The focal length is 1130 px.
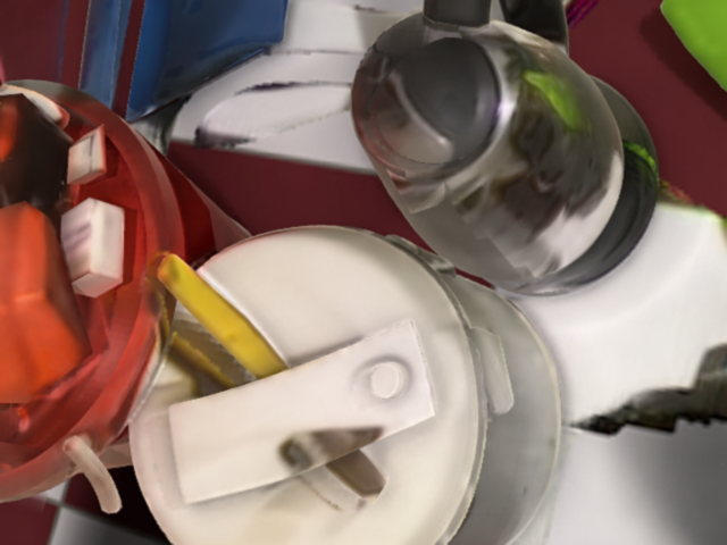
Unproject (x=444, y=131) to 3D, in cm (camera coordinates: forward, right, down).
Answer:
(61.2, 4.4, -7.7)

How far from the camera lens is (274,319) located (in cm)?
64.4

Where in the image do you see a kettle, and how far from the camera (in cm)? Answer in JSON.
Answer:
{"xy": [485, 156], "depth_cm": 60.8}

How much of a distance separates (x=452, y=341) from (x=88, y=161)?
0.783 ft

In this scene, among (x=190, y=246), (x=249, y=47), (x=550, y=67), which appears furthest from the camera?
(x=249, y=47)

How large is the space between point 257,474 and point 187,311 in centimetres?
11.3

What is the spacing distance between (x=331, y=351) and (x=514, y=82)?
0.178 metres

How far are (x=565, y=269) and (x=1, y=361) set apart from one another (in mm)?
360

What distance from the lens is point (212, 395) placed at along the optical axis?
2.053ft

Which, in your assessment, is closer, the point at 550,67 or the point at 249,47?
the point at 550,67

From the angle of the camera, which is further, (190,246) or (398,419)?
(190,246)

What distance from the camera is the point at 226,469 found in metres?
0.617

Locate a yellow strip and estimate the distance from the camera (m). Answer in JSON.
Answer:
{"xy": [260, 357], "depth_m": 0.626}

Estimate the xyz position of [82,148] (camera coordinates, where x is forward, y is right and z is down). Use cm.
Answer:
(66.5, -16.6, -7.3)

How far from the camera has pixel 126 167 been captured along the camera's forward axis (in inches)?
28.21

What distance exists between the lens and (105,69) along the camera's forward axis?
3.109ft

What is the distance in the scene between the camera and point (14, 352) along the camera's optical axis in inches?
24.42

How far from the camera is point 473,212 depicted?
0.648 m

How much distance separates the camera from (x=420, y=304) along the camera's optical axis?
614 millimetres
